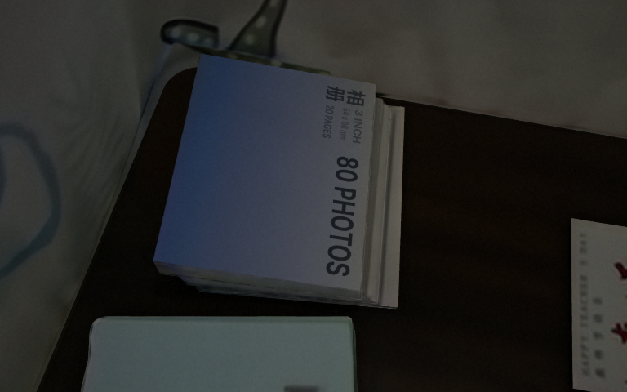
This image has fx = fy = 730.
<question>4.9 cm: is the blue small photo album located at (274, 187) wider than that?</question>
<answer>Yes.</answer>
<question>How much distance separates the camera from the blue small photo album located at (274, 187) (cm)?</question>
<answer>~44.7 cm.</answer>
